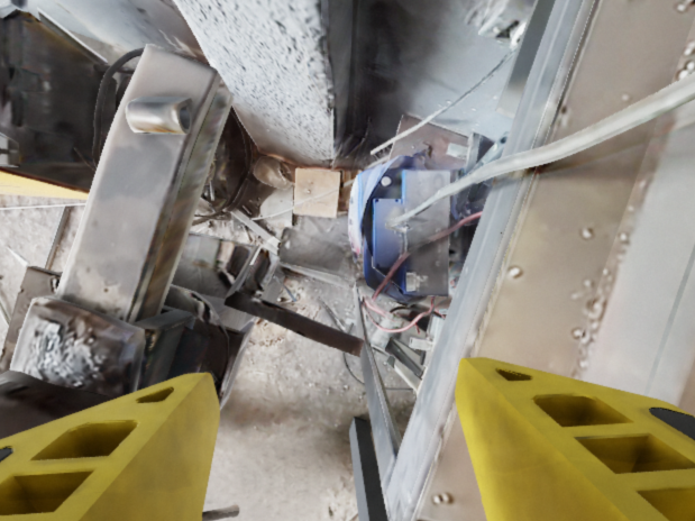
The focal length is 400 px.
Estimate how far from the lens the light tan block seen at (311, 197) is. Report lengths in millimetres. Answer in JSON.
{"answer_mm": 1049}
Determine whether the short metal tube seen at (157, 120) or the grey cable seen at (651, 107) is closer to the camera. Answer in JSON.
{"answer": "grey cable"}
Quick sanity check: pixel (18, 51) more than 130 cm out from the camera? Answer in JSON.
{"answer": false}
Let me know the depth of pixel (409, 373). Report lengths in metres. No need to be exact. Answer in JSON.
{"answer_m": 0.93}
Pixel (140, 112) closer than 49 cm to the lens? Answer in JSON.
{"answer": true}
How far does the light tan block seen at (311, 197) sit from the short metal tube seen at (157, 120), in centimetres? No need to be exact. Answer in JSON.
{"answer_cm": 80}
